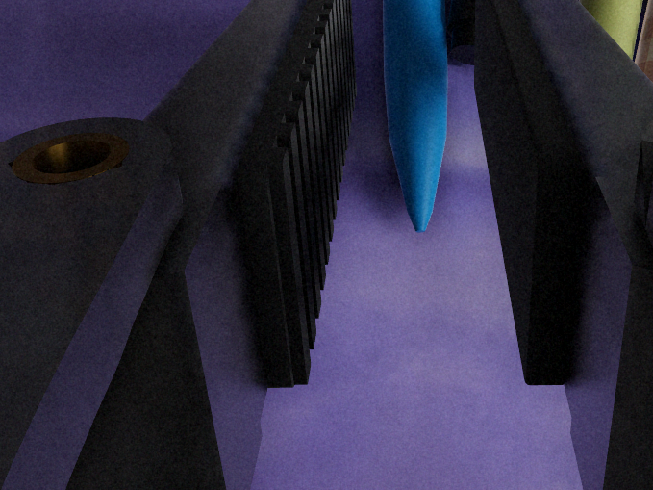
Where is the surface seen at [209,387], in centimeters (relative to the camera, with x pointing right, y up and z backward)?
(-0.7, -0.8, -4.8)

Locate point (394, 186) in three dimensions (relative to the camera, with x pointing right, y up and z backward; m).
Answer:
(0.011, 0.009, -0.124)

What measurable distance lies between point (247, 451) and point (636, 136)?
3.5 cm

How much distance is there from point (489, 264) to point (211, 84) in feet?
0.218

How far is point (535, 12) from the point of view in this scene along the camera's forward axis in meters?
0.077

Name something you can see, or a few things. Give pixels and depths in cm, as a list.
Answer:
- blue pen (420,157): 11.7 cm

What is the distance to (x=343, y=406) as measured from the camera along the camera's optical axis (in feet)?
0.388

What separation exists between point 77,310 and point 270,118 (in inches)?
1.21

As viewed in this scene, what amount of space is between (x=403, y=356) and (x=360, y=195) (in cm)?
2.6

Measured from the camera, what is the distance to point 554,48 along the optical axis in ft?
0.222

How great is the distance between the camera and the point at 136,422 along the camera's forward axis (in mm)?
48

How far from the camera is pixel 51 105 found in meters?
0.134

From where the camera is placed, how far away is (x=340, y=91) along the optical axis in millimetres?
93

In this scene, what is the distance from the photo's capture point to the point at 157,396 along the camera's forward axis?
0.047 metres

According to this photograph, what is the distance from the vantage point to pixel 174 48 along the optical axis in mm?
134
